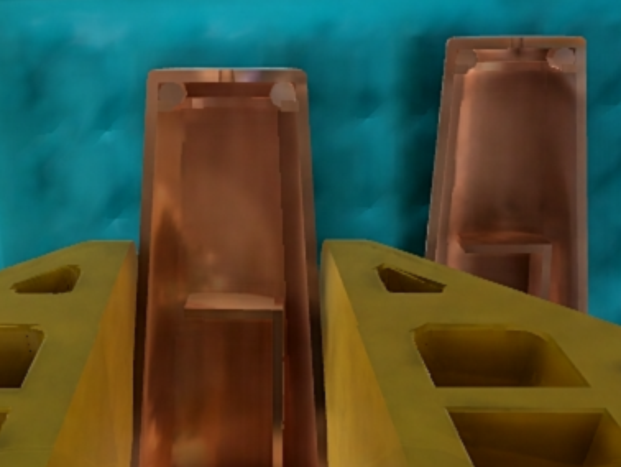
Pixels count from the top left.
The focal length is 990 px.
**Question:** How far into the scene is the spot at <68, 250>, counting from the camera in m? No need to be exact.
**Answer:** around 0.09 meters

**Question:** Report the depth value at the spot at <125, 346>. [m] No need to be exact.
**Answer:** around 0.09 meters

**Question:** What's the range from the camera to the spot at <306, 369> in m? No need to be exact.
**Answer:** around 0.10 meters

